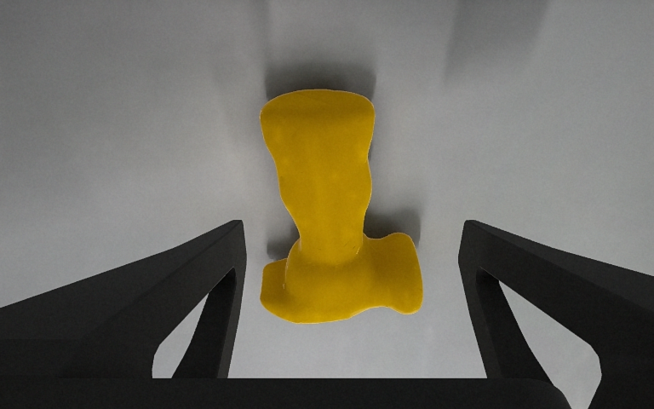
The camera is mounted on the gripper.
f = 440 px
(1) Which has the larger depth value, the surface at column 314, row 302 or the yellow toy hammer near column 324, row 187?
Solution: surface at column 314, row 302
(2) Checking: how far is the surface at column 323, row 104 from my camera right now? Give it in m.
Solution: 0.150
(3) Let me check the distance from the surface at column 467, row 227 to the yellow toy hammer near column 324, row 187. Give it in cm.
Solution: 5.9
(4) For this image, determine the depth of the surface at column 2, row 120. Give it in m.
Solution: 0.168
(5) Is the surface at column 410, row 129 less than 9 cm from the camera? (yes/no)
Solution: No
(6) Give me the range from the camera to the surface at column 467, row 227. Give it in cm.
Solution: 11.8
